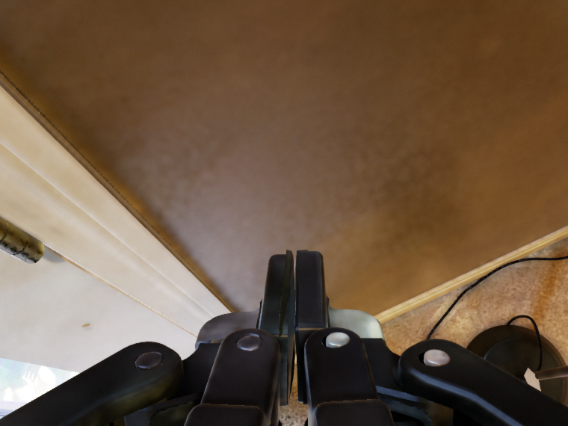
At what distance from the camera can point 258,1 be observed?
0.837 feet

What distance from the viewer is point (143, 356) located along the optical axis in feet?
0.348

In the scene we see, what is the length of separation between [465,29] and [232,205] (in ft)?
0.679

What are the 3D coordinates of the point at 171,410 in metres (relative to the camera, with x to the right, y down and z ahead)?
(-0.021, 0.036, 0.103)

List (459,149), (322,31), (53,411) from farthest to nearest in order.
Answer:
(459,149) → (322,31) → (53,411)

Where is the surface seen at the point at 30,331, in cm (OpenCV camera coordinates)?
(-22.0, 10.3, 49.4)

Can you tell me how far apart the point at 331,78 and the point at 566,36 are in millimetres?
206

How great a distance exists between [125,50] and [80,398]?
18.7 cm

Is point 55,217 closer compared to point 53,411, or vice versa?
point 53,411

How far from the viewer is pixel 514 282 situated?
4.126 feet

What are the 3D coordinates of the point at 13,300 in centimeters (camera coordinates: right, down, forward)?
(-20.3, 6.5, 42.7)

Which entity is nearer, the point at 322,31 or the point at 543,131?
the point at 322,31

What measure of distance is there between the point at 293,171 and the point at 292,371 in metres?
0.295

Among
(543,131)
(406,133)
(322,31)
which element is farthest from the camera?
(543,131)

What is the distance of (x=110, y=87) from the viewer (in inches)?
10.47

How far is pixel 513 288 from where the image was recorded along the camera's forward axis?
1.253 meters

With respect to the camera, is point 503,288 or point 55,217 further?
point 503,288

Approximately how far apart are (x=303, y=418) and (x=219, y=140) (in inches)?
39.05

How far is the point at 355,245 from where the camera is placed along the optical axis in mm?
670

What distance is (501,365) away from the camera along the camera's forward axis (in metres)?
1.155

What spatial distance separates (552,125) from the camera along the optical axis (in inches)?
22.86

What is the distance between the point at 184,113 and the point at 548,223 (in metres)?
0.977

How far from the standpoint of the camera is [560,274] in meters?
1.253
